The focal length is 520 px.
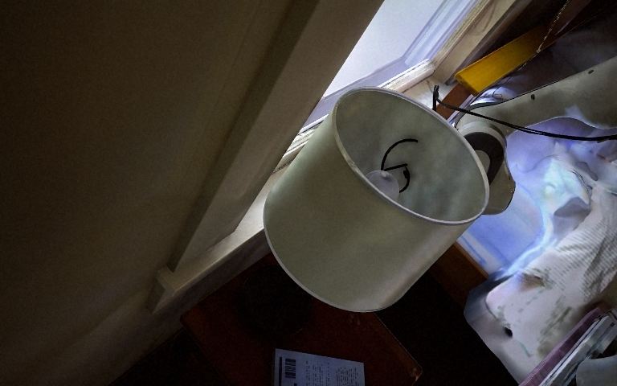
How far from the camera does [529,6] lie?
1.563 meters

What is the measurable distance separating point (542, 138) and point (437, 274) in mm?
461

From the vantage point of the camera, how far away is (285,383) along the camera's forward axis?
38.19 inches

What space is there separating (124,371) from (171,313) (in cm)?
28.9

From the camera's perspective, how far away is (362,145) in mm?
904

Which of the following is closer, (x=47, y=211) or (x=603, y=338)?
(x=47, y=211)

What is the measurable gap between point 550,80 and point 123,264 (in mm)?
1426

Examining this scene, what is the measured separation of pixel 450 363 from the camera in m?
1.825

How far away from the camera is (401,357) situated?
1.136 m

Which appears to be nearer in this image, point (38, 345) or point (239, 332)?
point (38, 345)

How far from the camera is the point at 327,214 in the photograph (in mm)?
691

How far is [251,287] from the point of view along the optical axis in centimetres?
103.5

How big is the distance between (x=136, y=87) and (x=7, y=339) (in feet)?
1.233

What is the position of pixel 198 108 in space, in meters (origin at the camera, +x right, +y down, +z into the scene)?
(-0.102, -0.079, 0.480)

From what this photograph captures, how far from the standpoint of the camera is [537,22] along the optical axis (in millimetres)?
2123

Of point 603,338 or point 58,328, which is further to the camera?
point 603,338

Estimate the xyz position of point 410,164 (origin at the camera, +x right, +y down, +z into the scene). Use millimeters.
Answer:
(177, -49, 896)
